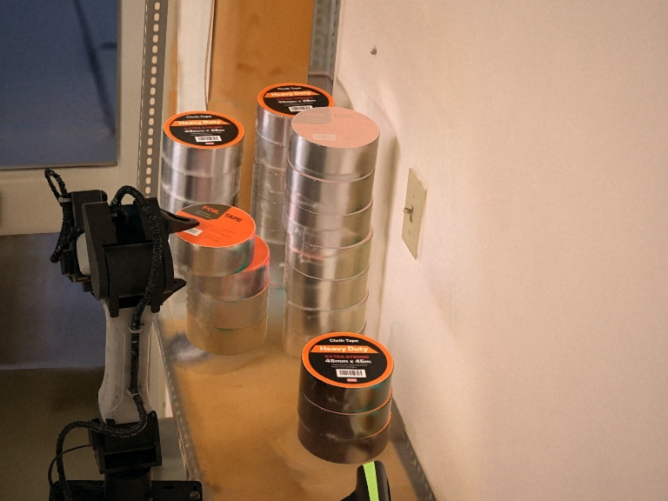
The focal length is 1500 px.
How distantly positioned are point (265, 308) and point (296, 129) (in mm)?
312

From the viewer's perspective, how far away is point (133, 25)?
271.5 cm

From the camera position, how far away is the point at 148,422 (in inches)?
76.21

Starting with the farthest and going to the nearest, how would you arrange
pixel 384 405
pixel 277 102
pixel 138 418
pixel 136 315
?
pixel 277 102, pixel 384 405, pixel 138 418, pixel 136 315

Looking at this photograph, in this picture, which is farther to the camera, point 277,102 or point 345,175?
point 277,102

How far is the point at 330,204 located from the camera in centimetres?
216.8

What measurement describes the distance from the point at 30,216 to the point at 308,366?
98.2 cm

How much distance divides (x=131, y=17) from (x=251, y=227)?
64.6 centimetres

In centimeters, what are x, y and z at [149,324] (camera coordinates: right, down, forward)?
(-22.7, 9.1, 184.2)

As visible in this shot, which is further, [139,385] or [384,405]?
[384,405]

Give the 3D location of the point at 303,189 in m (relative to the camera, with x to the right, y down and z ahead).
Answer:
(-0.045, -0.089, 2.170)

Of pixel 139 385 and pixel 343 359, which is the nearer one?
pixel 139 385

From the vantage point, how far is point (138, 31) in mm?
2724

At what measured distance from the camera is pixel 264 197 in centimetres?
242.0

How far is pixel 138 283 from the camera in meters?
1.789

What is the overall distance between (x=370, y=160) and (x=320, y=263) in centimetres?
17.2

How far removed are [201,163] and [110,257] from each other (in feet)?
1.948

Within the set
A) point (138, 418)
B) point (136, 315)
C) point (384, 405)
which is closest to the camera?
point (136, 315)

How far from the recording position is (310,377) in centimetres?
207.7

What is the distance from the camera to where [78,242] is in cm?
199.7

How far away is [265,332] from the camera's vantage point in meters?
2.358

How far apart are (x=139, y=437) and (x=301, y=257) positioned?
41.6cm

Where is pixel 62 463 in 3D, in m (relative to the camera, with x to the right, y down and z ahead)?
(-0.356, 0.279, 1.969)
